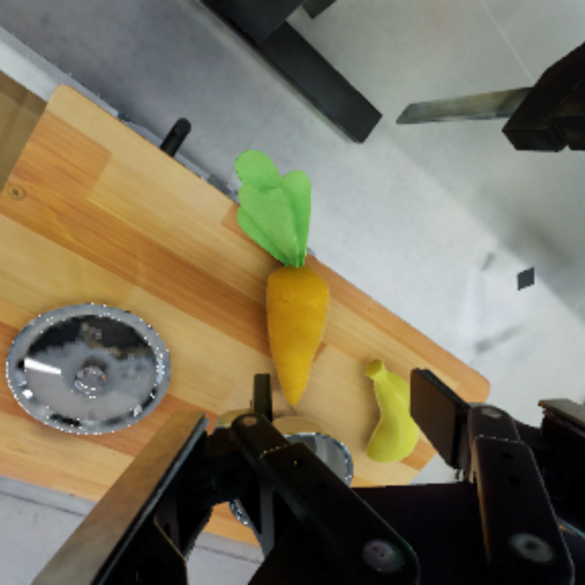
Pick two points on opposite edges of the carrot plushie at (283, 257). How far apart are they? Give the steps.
Actual size ≈ 15.4 cm
Opposite edges: (265, 154), (306, 385)
Size in the image = sqrt((306 - 265)^2 + (385 - 154)^2) = 235 px
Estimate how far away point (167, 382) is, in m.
0.263
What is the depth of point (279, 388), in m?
0.291
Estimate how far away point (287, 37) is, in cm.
67.4
